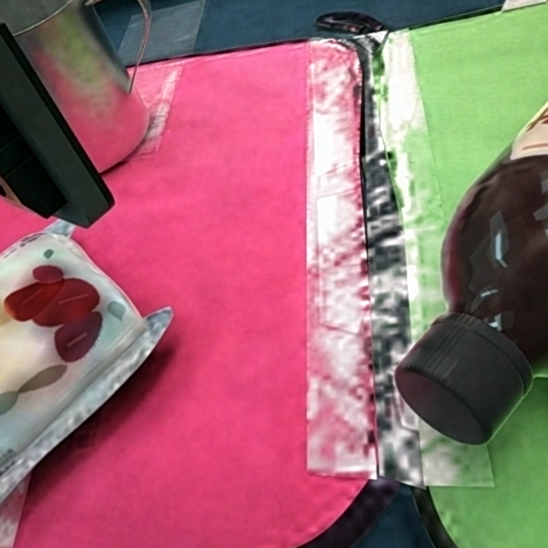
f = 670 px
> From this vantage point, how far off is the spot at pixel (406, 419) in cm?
20.8 cm
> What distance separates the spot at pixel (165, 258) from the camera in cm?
28.6 cm
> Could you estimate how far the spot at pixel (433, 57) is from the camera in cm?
34.0 cm
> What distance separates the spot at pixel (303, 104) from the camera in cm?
33.9 cm
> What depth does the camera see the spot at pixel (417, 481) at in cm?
19.3 cm
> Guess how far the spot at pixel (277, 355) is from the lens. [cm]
23.7 cm
